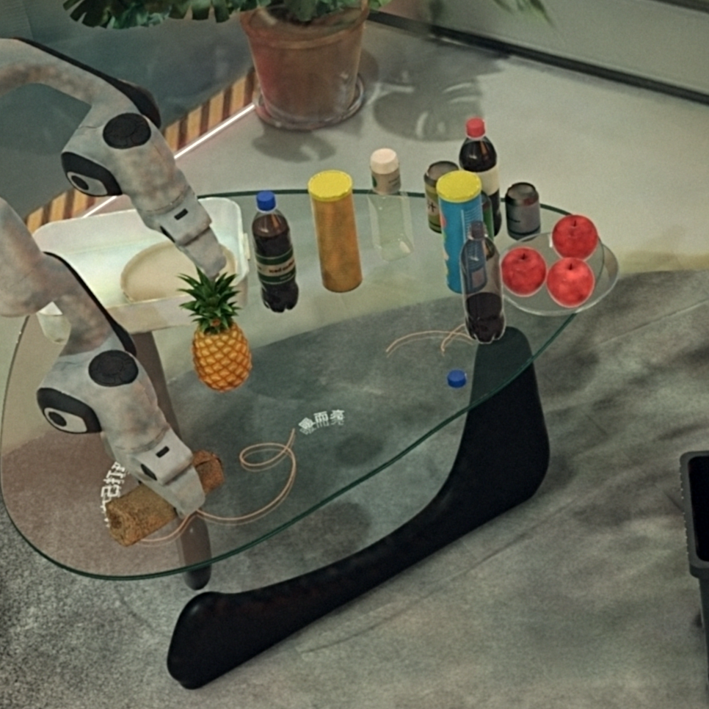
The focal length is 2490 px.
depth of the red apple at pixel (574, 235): 403 centimetres
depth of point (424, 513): 412 centimetres
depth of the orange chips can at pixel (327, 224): 400 centimetres
